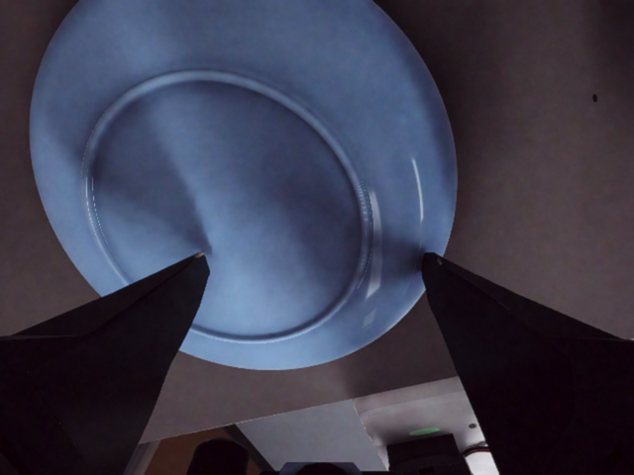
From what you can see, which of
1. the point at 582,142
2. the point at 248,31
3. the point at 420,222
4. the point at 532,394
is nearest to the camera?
the point at 532,394

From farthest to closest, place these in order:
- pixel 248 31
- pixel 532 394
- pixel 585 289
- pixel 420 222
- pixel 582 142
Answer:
pixel 585 289 > pixel 582 142 > pixel 420 222 > pixel 248 31 > pixel 532 394

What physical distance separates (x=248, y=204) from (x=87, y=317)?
0.201 feet

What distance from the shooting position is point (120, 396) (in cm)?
7.3

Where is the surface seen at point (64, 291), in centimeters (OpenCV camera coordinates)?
(-16.1, 3.4, 18.6)

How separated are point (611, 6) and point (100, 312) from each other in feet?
0.654

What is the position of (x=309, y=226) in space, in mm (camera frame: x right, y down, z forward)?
(-3, -4, 115)

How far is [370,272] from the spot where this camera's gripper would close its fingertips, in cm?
2.4

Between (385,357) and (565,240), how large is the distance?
0.124m

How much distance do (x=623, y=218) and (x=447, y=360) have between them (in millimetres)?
125

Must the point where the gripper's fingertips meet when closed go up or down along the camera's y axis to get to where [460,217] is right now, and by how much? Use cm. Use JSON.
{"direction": "up", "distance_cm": 2.2}

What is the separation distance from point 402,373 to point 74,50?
0.779ft

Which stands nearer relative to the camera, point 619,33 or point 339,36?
point 339,36

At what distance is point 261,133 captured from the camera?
0.334 feet

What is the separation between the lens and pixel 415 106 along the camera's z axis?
98 millimetres

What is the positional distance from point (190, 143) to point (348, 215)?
63 millimetres

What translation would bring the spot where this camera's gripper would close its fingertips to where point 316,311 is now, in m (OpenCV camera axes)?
(0.001, 0.022, 0.013)

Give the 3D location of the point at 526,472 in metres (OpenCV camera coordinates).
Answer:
(0.049, 0.055, 0.068)

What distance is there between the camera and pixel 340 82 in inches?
3.63

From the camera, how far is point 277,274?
0.417 ft

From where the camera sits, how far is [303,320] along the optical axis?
0.137 m

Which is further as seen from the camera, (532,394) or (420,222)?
(420,222)

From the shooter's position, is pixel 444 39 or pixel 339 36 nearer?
pixel 339 36

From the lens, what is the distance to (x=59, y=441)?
59 mm

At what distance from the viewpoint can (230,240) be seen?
0.122 meters

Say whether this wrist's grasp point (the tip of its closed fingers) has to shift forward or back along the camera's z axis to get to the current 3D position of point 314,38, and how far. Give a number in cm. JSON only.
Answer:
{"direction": "back", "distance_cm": 3.1}

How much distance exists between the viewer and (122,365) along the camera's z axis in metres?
0.073
